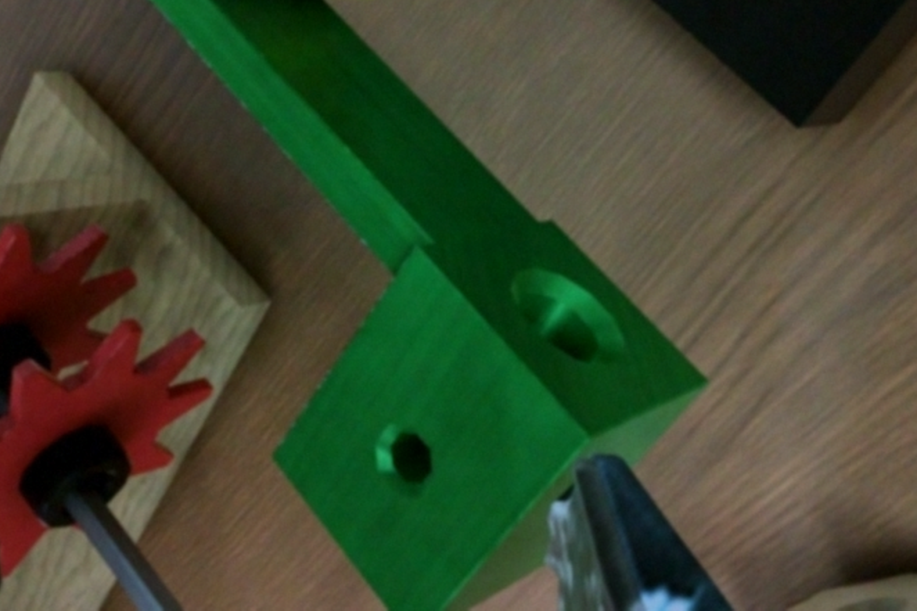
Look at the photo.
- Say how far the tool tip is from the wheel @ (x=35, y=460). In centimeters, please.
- 20.6 centimeters
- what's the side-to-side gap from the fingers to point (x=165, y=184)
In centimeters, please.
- 6.0 centimeters left
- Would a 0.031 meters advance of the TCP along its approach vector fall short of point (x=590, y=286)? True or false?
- True
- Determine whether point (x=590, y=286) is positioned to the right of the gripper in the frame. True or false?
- True
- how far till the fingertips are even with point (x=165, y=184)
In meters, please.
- 0.234 meters
